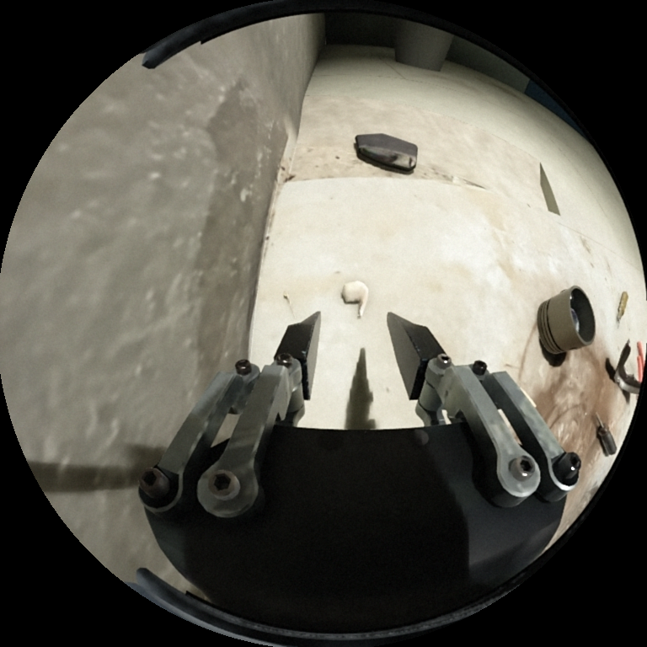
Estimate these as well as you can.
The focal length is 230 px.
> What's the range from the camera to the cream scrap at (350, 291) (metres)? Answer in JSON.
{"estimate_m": 0.178}
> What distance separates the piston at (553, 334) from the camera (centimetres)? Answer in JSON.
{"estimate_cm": 13.9}
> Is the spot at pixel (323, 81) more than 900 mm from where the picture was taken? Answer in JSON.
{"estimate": false}
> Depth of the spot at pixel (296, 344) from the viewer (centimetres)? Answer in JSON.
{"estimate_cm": 8.5}
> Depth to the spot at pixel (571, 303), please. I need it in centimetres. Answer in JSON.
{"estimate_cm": 13.8}
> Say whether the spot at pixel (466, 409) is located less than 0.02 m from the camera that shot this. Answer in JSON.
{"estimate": false}
